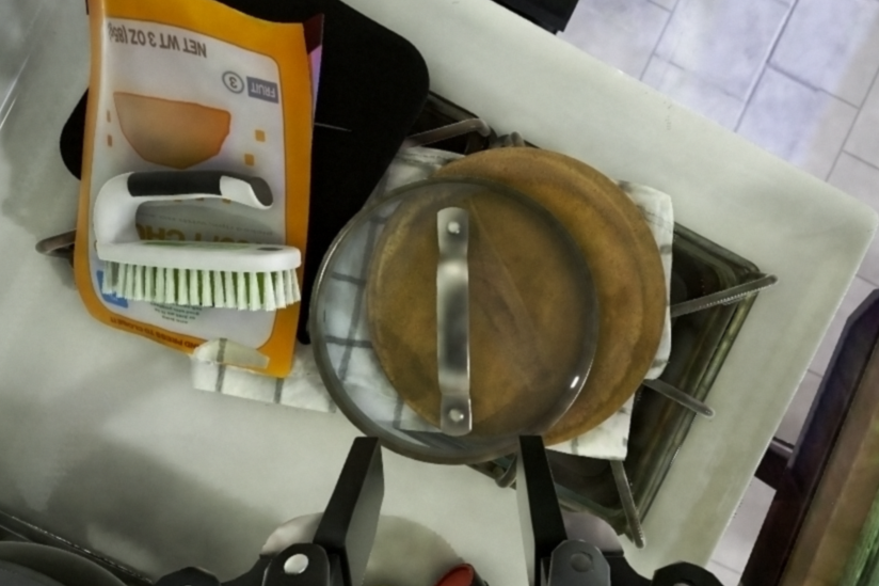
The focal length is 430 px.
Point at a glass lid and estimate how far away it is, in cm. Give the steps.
Location: (502, 328)
Endpoints: (309, 320), (598, 320)
Span in the image = 598 - 309 = 289 px
True span: about 16.5 cm
Depth = focal length * true span / span in the image = 430 * 16.5 / 289 = 24.6 cm
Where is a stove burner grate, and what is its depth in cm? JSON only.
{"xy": [756, 286], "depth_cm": 27.8}
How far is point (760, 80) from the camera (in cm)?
123.9
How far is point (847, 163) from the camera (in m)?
1.250
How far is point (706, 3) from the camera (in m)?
1.232
